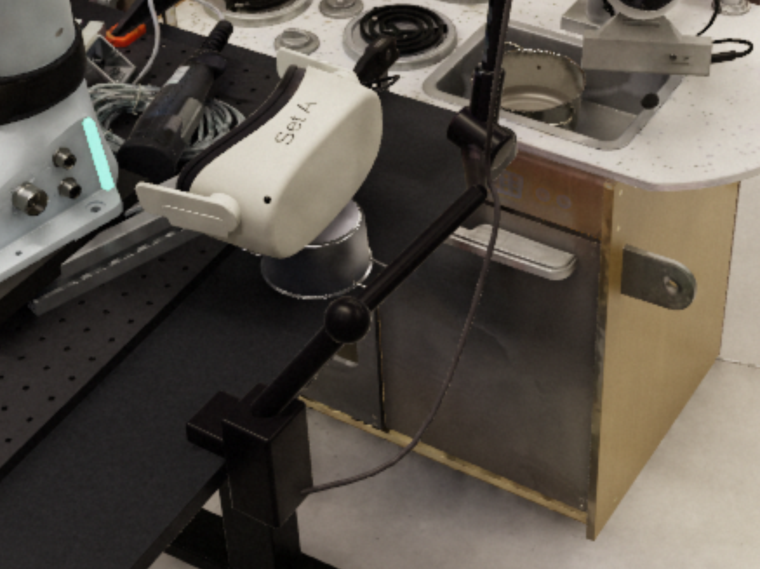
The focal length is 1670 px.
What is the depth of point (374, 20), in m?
1.97
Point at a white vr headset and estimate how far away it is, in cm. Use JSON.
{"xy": [320, 134], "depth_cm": 130.4}
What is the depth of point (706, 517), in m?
2.11
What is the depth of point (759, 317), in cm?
240.7
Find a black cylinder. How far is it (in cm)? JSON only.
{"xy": [178, 101], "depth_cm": 151.5}
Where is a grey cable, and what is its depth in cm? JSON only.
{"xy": [122, 94], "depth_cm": 159.3}
